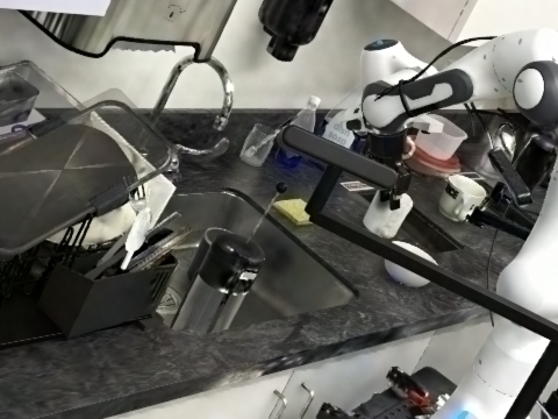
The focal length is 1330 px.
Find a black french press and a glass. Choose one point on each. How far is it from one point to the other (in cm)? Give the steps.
Black french press: at (217, 296), depth: about 230.4 cm
Glass: at (257, 151), depth: about 286.2 cm
Difference in the image plane: about 23.8 cm
Depth difference = 286.2 - 230.4 = 55.8 cm
Distance = sqrt(difference in the image plane^2 + depth difference^2) = sqrt(23.8^2 + 55.8^2) = 60.7 cm
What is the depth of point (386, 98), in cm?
244.7
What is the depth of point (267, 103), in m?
2.918
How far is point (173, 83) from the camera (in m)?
2.477
